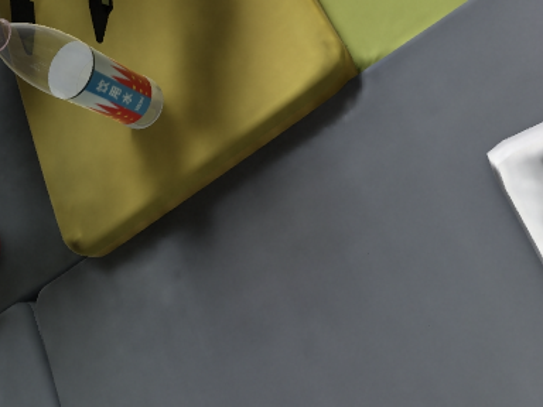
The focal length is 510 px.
**Depth of the surface at <116, 112> minus depth of the surface at <508, 168>, in centimeters? Digits only.**
11.4

**Tell me the distance from the camera to the clear water bottle at pixel <94, 72>. Answer in centimeters. Digits only.**
53.5

**Guess how far the surface at <106, 95> is from the lens. Answer in centimeters. Digits only.**
56.1

**Could you check if the surface at <539, 126> is closer to the camera than 23 cm? True or false?**
false

